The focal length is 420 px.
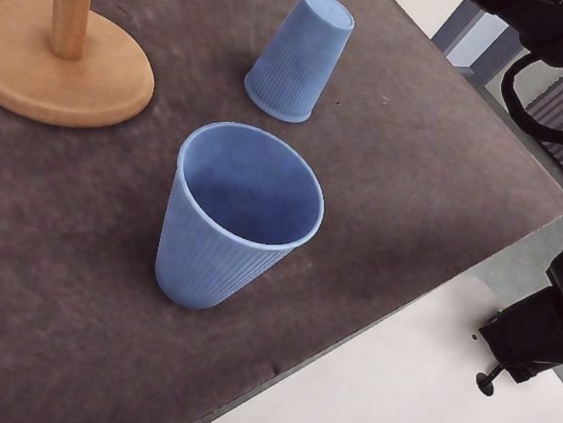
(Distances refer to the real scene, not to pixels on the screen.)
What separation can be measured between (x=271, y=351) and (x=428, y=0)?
1409mm

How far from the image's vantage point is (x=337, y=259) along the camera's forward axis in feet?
1.194

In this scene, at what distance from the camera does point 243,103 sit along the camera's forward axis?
428mm

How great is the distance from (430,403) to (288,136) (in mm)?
272

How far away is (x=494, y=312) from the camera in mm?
424

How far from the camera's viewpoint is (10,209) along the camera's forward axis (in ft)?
0.846

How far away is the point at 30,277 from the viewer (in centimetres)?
24.1

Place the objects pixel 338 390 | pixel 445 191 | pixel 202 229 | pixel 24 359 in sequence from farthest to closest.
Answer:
pixel 445 191 > pixel 338 390 > pixel 24 359 > pixel 202 229

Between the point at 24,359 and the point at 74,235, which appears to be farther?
the point at 74,235

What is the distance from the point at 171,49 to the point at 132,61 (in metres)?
0.069

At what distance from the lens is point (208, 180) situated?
0.860 feet

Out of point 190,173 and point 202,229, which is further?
point 190,173

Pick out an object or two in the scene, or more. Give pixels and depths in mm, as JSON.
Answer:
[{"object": "blue cup", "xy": [231, 185], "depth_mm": 270}, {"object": "wooden cup rack", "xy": [38, 66], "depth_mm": 316}]

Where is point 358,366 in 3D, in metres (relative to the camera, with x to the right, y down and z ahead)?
(0.058, 0.116, 0.313)

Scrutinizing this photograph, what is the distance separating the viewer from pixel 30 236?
0.832 feet

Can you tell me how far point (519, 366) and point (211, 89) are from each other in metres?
0.383

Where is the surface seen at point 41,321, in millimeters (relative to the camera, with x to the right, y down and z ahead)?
(-135, 62, 230)

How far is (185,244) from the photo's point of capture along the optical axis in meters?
0.215
